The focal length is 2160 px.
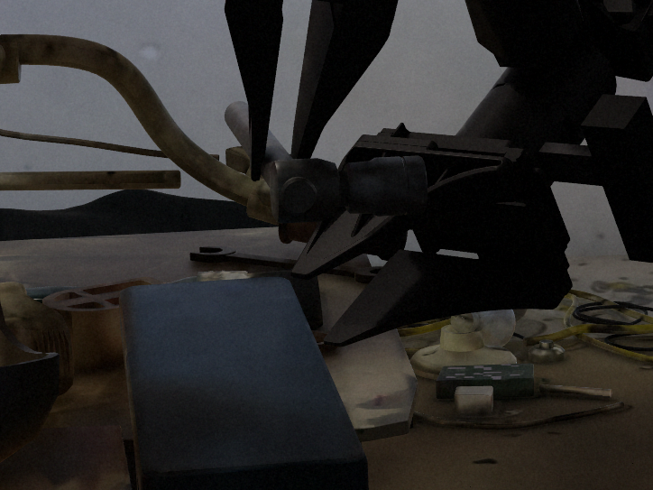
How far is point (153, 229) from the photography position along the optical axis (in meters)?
2.405

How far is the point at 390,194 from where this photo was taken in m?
0.775

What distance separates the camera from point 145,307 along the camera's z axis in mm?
1076

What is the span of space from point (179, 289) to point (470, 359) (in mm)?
1112

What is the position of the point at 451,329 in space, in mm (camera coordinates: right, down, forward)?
(129, 88, 2233)

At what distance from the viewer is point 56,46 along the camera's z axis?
1.381 meters

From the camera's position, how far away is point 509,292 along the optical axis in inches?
43.94

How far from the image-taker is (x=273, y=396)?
0.925 meters

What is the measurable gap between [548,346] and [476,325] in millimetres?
86

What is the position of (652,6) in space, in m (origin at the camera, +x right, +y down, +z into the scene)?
(0.179, -0.131, 1.186)

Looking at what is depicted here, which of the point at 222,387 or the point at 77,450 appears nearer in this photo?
the point at 222,387

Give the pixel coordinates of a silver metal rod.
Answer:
(303,191)

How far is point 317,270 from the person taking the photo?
109.0 cm

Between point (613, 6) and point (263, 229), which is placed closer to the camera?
point (613, 6)

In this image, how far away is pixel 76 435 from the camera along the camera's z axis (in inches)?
41.73

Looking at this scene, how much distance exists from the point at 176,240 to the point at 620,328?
879mm

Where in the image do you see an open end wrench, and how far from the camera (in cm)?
(210, 255), 146.0 cm

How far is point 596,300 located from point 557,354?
0.247m

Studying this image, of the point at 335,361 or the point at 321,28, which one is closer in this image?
the point at 321,28
